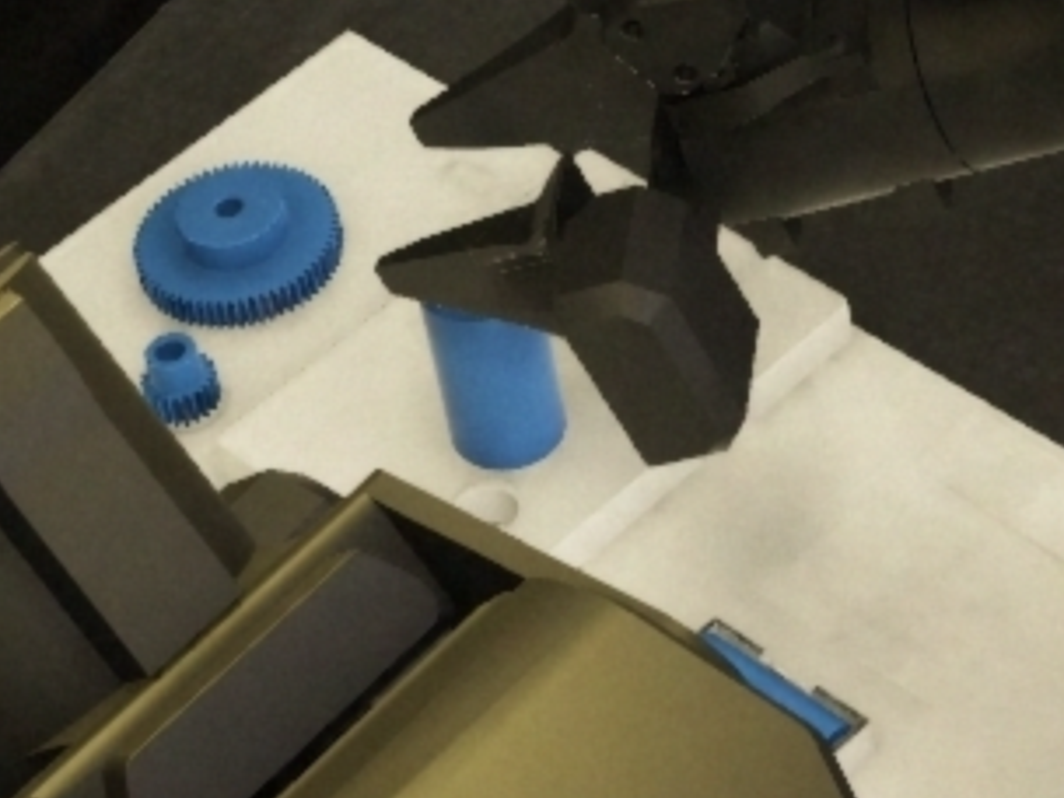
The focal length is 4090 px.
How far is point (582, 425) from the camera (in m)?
1.13
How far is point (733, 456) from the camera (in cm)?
112.6
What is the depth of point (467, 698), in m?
0.52
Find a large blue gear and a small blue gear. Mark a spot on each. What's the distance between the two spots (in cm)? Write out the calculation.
Large blue gear: at (215, 274), depth ≈ 120.5 cm
Small blue gear: at (169, 372), depth ≈ 116.5 cm
Gap across the image ≈ 2.9 cm
Depth gap = 120.5 − 116.5 = 4.0 cm
Total distance = √(gap across the image² + depth gap²) = √(2.9² + 4.0²) = 4.9 cm
